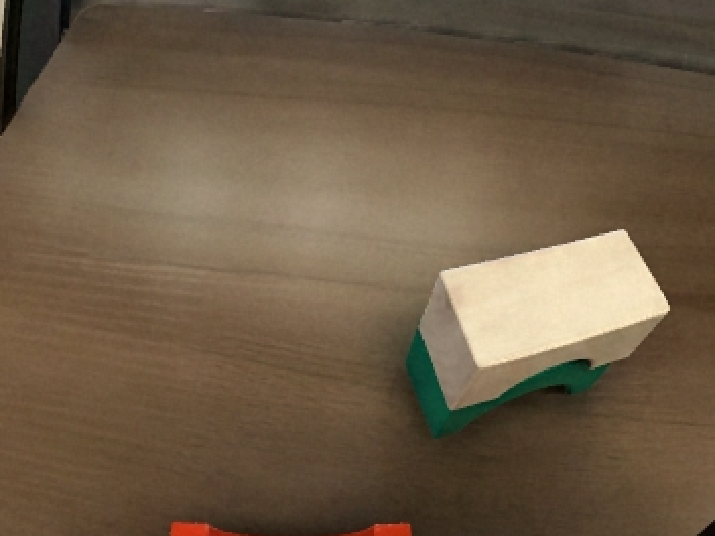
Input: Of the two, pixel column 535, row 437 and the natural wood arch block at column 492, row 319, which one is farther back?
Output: pixel column 535, row 437
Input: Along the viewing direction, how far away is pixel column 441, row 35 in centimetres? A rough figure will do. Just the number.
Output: 34
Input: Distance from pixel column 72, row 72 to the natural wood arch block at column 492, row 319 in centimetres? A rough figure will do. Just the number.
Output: 24
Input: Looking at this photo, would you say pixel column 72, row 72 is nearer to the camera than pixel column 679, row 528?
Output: no
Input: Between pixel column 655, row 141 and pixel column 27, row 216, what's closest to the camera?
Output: pixel column 27, row 216
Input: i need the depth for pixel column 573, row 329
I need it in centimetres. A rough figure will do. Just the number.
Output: 16
